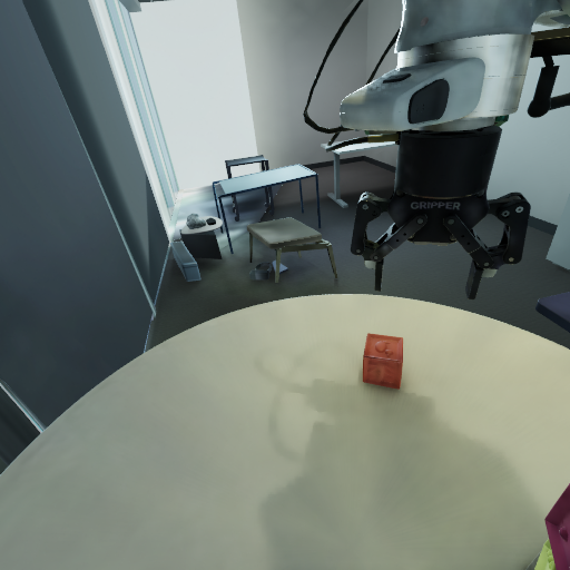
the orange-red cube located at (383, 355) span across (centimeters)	5
